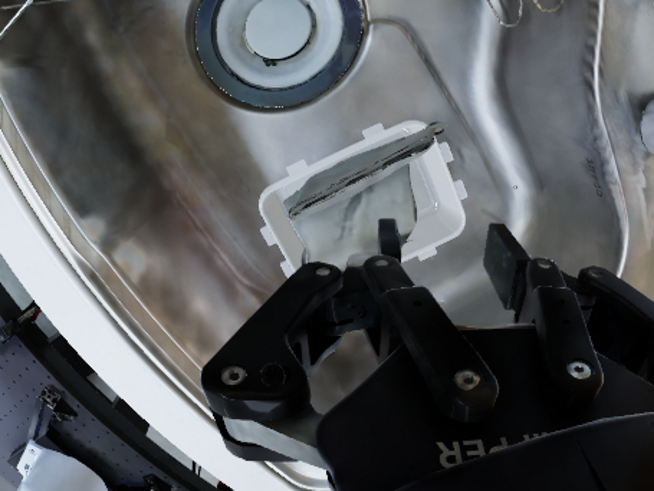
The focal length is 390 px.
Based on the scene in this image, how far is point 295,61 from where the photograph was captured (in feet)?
1.335

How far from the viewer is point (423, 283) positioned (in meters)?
0.468

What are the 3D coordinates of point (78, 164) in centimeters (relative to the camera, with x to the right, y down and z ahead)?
(-20.4, -6.5, 27.0)

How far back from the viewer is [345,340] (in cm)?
48.3

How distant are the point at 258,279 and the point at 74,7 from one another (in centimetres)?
39.5

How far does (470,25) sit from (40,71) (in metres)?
0.430

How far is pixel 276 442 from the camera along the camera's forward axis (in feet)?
0.255

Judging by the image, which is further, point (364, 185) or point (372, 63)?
point (372, 63)

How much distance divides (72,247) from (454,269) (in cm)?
40.8

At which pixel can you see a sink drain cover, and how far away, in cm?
[260, 46], 39.0 cm

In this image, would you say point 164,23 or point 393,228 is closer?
point 393,228

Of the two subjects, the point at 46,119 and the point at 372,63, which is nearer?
the point at 46,119

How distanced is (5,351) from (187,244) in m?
0.370

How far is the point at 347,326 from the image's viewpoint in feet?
0.399

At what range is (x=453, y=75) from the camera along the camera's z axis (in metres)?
0.380

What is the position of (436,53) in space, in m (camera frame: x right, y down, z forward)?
(0.114, -0.208, 0.373)

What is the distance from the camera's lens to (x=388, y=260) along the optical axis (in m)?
0.121

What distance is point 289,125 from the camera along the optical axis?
406mm
